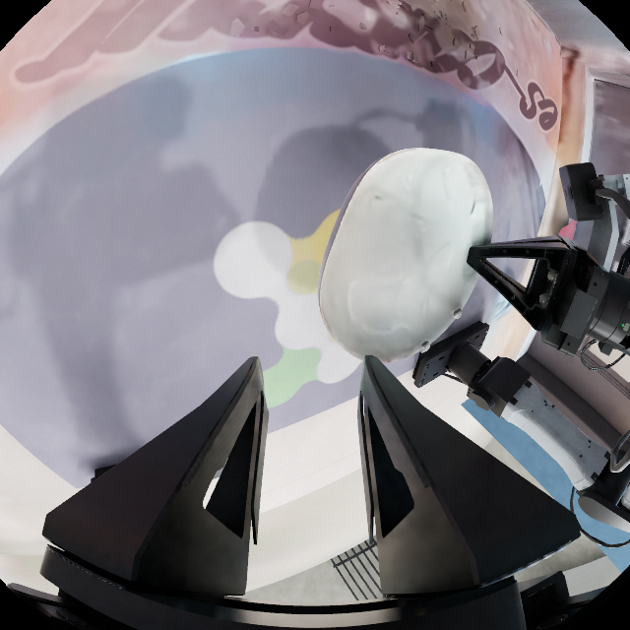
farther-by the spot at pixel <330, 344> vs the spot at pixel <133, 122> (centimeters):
20
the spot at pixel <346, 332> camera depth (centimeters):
18
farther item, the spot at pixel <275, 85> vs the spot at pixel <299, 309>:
spot at pixel <299, 309>
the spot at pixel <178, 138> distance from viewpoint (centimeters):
15
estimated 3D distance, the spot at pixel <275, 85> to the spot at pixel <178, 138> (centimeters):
8
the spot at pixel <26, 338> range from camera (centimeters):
15
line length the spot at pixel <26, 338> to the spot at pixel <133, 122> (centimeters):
20
